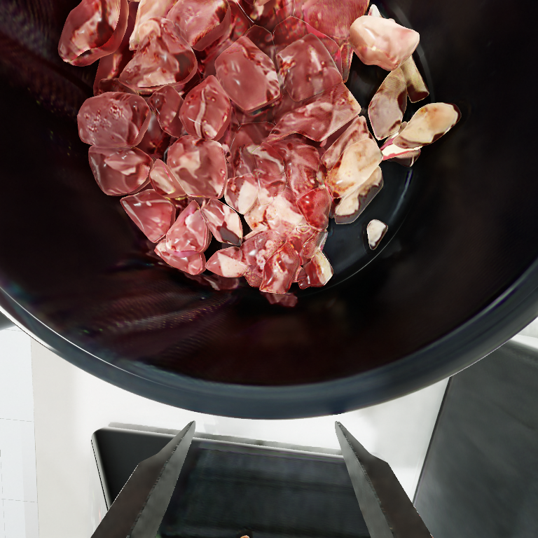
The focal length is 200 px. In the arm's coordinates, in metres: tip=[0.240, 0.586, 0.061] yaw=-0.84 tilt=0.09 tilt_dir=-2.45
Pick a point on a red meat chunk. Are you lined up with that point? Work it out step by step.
Red meat chunk: pixel (106, 31)
Spot straight below the gripper: (267, 345)
Gap right in the picture ≈ -0.110 m
Gap up in the picture ≈ 0.261 m
Picture right, in the arm's axes = (cos(yaw), sin(yaw)) = (cos(-0.84), sin(-0.84)) = (0.667, -0.745)
Picture up, in the arm's axes = (-sin(yaw), cos(yaw)) = (0.745, 0.667)
Move = gap right · picture right + gap up · picture up = -0.110 · (0.667, -0.745) + 0.261 · (0.745, 0.667) = (0.121, 0.256) m
Goal = tip + move = (0.240, 0.586) + (0.121, 0.256) = (0.361, 0.842) m
Length of the move = √(0.121² + 0.256²) = 0.283 m
Lined up (within 0.02 m)? 0.283 ≥ 0.02, so no
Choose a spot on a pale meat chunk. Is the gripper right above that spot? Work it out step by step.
Pale meat chunk: pixel (351, 174)
Spot straight below the gripper: (267, 345)
Gap right in the picture ≈ 0.074 m
Gap up in the picture ≈ 0.174 m
Picture right, in the arm's axes = (cos(yaw), sin(yaw)) = (cos(-0.84), sin(-0.84)) = (0.667, -0.745)
Picture up, in the arm's axes = (-sin(yaw), cos(yaw)) = (0.745, 0.667)
Move = gap right · picture right + gap up · picture up = 0.074 · (0.667, -0.745) + 0.174 · (0.745, 0.667) = (0.179, 0.061) m
Goal = tip + move = (0.240, 0.586) + (0.179, 0.061) = (0.419, 0.647) m
Length of the move = √(0.179² + 0.061²) = 0.189 m
Lined up (within 0.02 m)? 0.189 ≥ 0.02, so no
